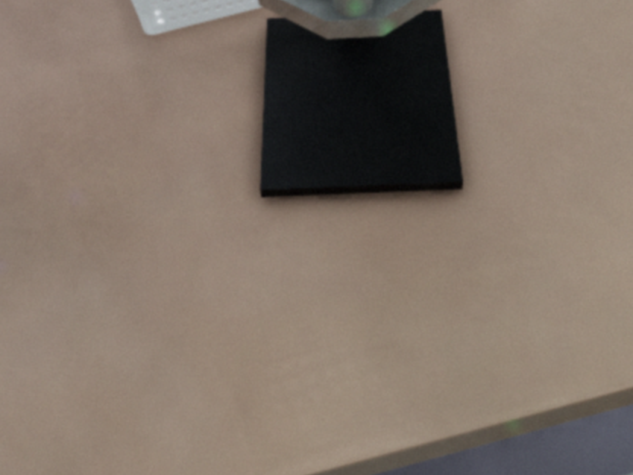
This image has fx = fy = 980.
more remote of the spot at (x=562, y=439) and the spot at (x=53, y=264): spot at (x=562, y=439)
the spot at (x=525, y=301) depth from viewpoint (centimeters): 63.0
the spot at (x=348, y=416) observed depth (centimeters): 59.2
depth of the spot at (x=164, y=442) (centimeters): 58.9
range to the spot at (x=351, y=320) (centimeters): 62.9
